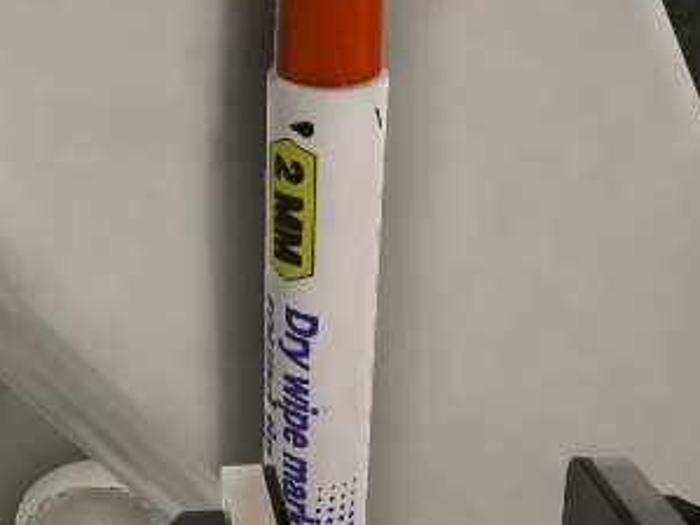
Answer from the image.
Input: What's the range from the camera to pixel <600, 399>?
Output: about 26.7cm
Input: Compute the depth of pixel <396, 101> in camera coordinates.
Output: about 23.4cm
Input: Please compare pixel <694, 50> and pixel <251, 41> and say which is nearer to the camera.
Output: pixel <251, 41>
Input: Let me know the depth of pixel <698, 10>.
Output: about 120.4cm
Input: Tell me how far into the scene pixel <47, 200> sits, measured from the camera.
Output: about 23.2cm
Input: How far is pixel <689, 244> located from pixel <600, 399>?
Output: about 3.4cm
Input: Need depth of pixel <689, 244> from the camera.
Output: about 25.4cm
